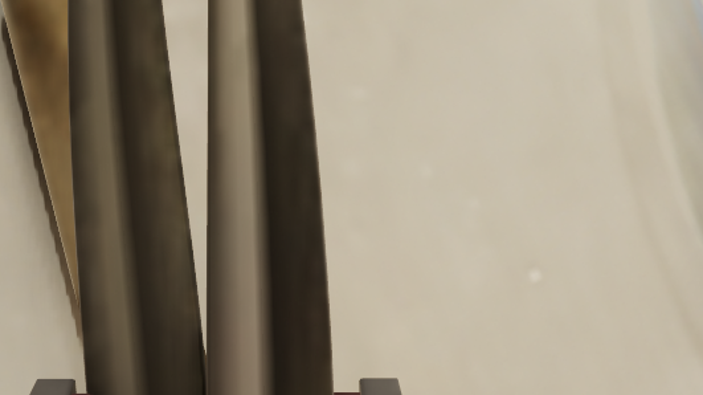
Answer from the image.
Tell me how far into the scene the dark grey utensil seen at (x=260, y=342) sits, measured from the camera. Report lengths in metres. Number only.
0.098

Less than 0.15 meters between the lens and the spot at pixel (x=176, y=171)?
yes

need distance the spot at pixel (x=289, y=41) to the spot at pixel (x=142, y=379)
Report lengths in metres. Number only.
0.033

Less than 0.052 meters between the lens and the spot at pixel (x=220, y=64)?
no

I want to know how far the spot at pixel (x=215, y=394) is from the camera. Report lengths in metres. Number only.
0.100

Find the real distance, not the image one, between the spot at pixel (x=215, y=394) and the dark grey utensil seen at (x=260, y=342). Report lengths in metres. Number only.
0.007

how far away is the spot at pixel (x=142, y=379) from the camera in this shot
Report lengths in metres. Number only.
0.103

